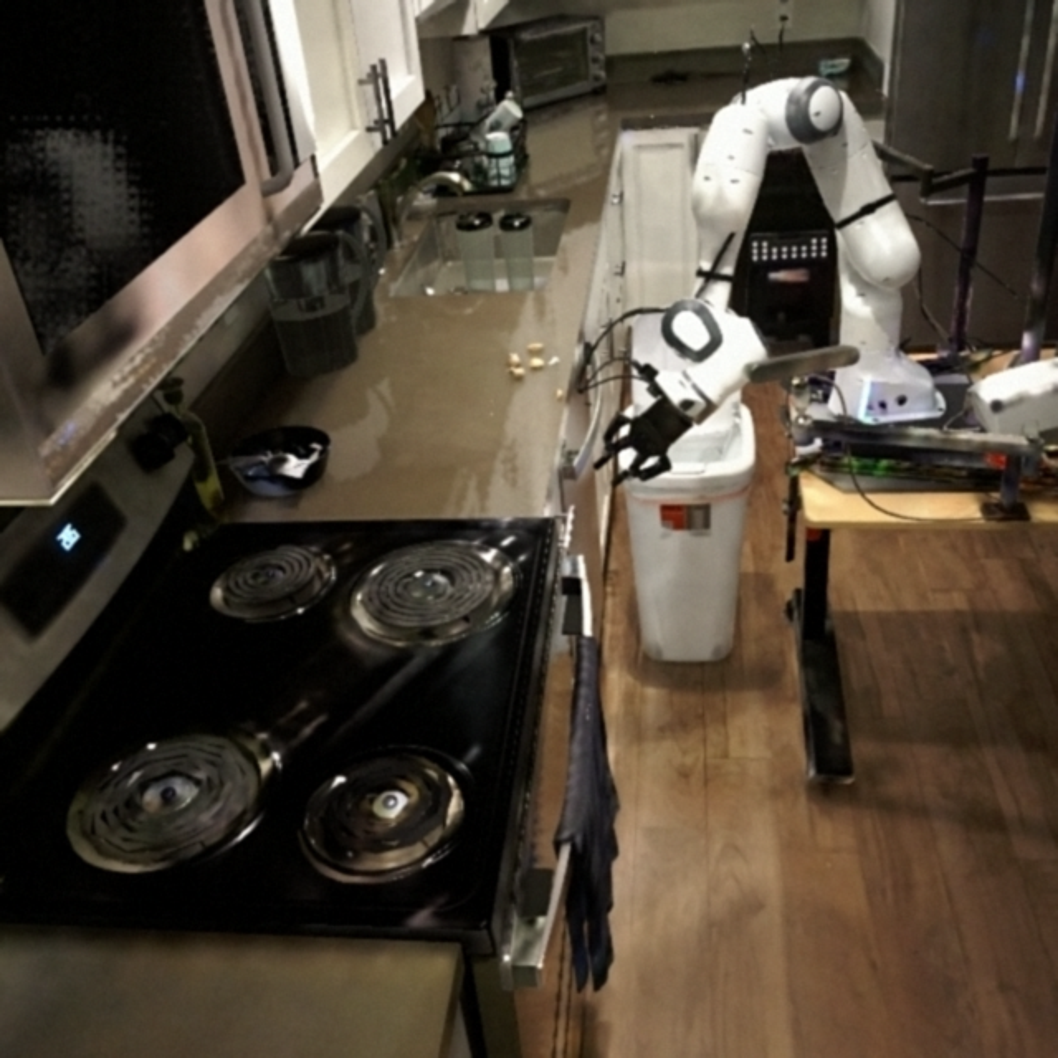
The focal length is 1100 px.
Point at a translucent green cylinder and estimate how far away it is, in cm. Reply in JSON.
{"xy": [475, 238], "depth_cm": 292.9}
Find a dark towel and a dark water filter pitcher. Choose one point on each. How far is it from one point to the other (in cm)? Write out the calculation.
Dark towel: pixel (582, 822), depth ≈ 126.2 cm
Dark water filter pitcher: pixel (314, 290), depth ≈ 214.3 cm
Gap across the image ≈ 93.5 cm
Depth gap = 214.3 - 126.2 = 88.1 cm
Distance = √(gap across the image² + depth gap²) = √(93.5² + 88.1²) = 128.5 cm
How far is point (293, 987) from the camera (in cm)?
104.0
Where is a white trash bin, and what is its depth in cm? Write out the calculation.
Pixel: (703, 582)
Opposite edges: (634, 580), (738, 576)
Size in the image = √((738 - 634)² + (580 - 576)²) = 104 px
Actual size ≈ 25.0 cm
Distance from the camera = focal length × actual size / size in the image = 1100 × 25.0 / 104 = 264.4 cm
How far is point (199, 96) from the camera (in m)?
1.107
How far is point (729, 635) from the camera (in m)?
2.753
